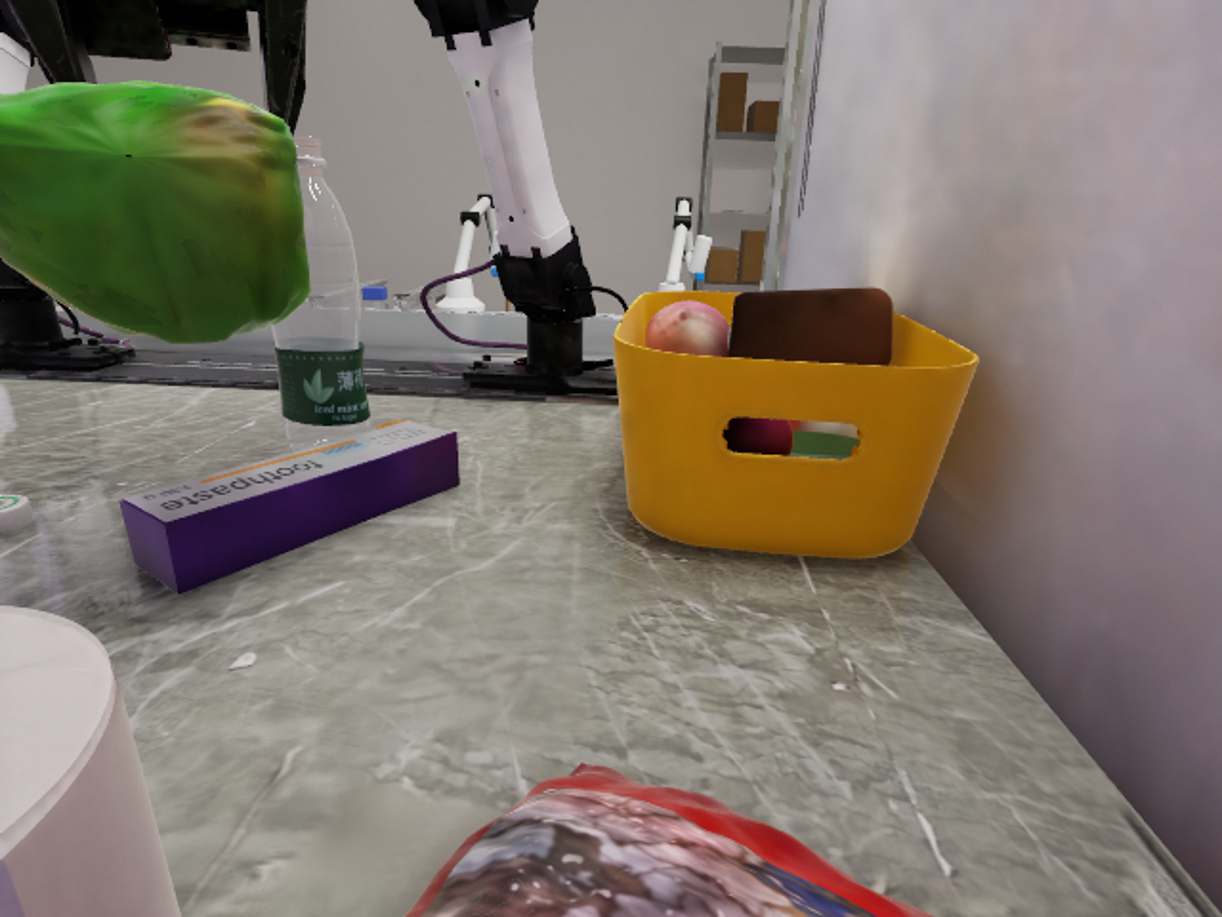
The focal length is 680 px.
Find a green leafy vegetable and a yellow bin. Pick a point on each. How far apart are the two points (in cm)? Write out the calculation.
Green leafy vegetable: pixel (142, 186), depth ≈ 24.0 cm
Yellow bin: pixel (669, 396), depth ≈ 36.4 cm
Offset across the image ≈ 20.8 cm
Depth offset = 36.4 - 24.0 = 12.4 cm
Total distance = √(offset across the image² + depth offset²) = √(20.8² + 12.4²) = 24.2 cm
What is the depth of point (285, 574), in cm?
36.3
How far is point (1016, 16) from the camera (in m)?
0.385
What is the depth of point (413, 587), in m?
0.354
